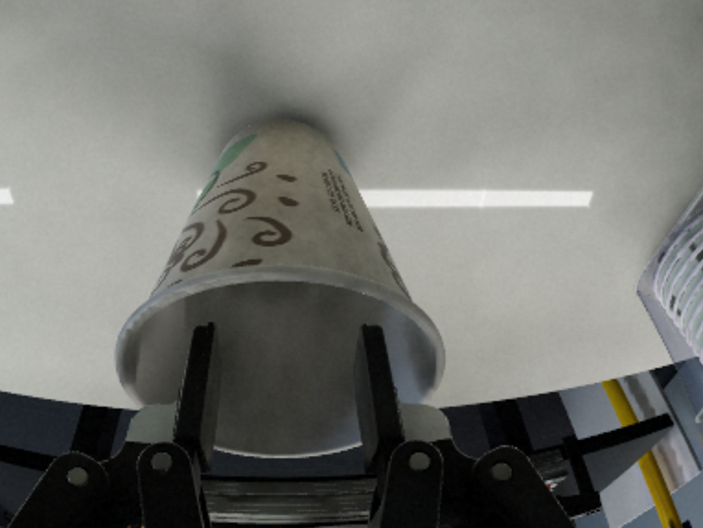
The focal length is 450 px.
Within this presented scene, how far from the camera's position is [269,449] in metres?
0.14

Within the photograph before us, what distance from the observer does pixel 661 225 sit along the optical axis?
0.26 m

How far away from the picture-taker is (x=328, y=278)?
9.3 cm

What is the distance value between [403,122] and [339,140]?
30 millimetres

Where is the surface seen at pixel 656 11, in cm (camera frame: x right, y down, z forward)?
(16.0, -11.6, 16.9)

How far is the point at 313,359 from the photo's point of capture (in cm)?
17.1

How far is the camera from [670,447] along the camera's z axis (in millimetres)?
1324

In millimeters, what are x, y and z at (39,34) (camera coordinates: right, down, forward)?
(-130, -95, 141)

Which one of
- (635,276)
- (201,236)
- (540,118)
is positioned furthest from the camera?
(635,276)

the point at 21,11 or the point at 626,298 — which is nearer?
the point at 21,11

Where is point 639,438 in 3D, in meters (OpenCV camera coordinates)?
(0.424, 0.262, 0.545)

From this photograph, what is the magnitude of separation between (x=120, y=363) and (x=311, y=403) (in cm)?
7.4

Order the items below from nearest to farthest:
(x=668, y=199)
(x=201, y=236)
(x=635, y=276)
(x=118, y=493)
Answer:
(x=118, y=493) → (x=201, y=236) → (x=668, y=199) → (x=635, y=276)

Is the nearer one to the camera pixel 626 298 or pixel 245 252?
pixel 245 252

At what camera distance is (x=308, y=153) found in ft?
0.52

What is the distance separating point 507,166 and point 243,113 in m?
0.13

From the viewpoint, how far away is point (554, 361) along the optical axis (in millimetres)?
345

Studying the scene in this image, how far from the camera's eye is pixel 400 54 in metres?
0.17

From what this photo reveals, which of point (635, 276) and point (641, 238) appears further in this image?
point (635, 276)

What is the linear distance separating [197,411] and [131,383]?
2.8 centimetres

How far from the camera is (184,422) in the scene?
0.10 metres

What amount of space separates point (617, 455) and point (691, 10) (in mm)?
617

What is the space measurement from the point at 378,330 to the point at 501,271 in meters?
0.16
